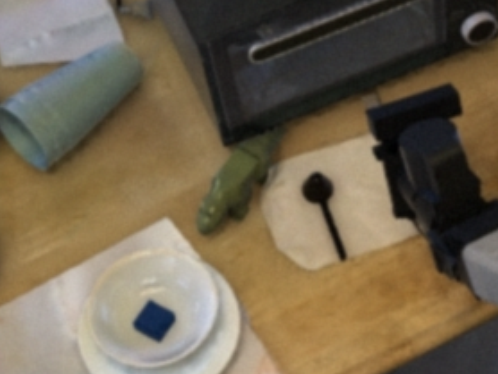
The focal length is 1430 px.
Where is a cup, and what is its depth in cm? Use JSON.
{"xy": [79, 110], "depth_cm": 161.1}
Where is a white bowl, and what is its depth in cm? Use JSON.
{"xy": [197, 301], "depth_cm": 155.8}
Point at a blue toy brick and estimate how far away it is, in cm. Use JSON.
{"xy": [153, 314], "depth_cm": 153.2}
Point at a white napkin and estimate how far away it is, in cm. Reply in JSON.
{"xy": [38, 24], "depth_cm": 173.7}
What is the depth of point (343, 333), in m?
1.563
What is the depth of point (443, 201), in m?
1.329
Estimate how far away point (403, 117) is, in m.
1.384
